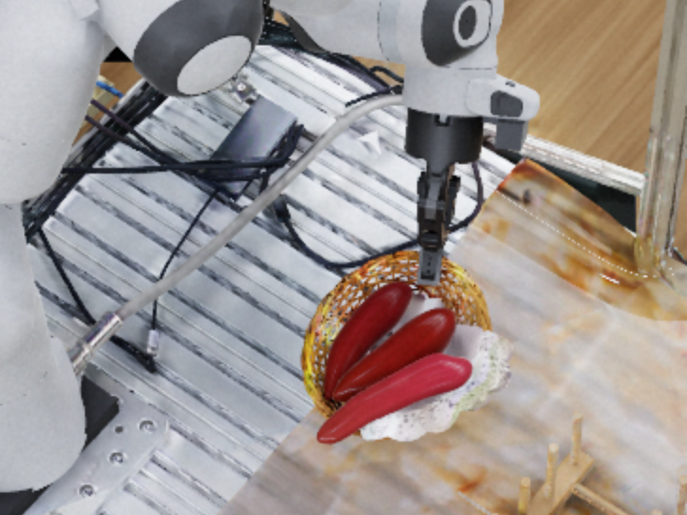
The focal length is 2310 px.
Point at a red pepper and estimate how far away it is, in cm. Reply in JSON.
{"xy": [442, 382], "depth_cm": 215.7}
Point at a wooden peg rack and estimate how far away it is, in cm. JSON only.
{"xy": [555, 480], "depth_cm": 217.6}
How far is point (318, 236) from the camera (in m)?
2.429
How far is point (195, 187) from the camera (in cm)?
248.1
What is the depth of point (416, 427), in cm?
213.7
